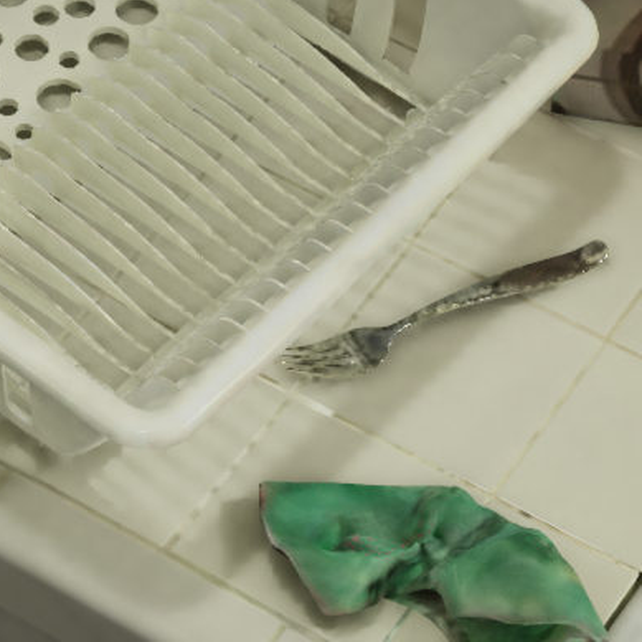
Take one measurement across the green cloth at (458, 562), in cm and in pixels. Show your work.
Actual span ≈ 13.0 cm
Endpoints: (287, 558), (570, 566)
Span in the image = √((570 − 287)² + (566 − 558)²) = 283 px
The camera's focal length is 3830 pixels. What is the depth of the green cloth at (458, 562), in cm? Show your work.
Depth = focal length × actual span ÷ span in the image = 3830 × 13.0 ÷ 283 = 175.9 cm
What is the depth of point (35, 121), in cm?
194.9
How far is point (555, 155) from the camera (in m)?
1.947
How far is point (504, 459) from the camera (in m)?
1.828
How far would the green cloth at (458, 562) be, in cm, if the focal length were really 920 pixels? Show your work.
Depth = focal length × actual span ÷ span in the image = 920 × 13.0 ÷ 283 = 42.3 cm
